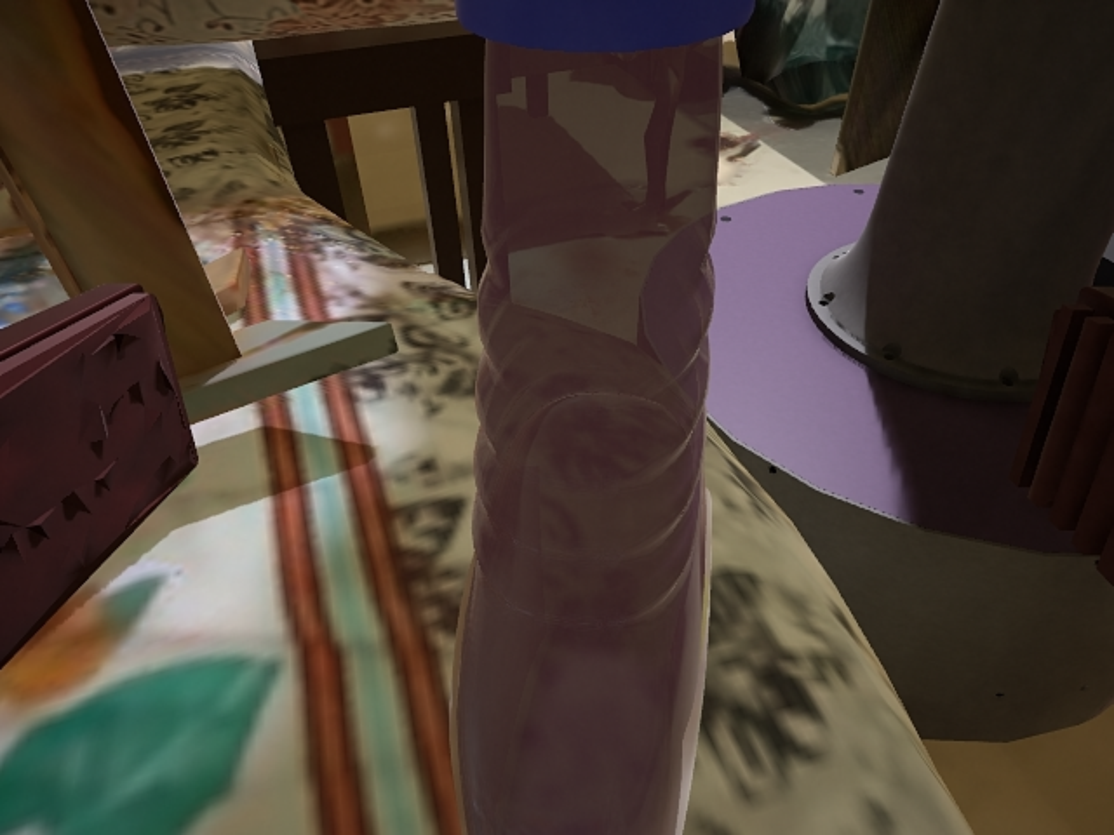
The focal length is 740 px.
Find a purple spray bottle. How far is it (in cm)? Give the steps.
Position in the image: (531, 656)
Endpoints: (478, 429), (704, 441)
Apparent span = √((704 - 478)² + (441 - 429)²) = 226 px
Physical span ≈ 3.2 cm
Distance = focal length × physical span / apparent span = 740 × 3.2 / 226 = 10.5 cm
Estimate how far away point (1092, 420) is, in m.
0.068
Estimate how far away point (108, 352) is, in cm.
7.0
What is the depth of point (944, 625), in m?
0.531
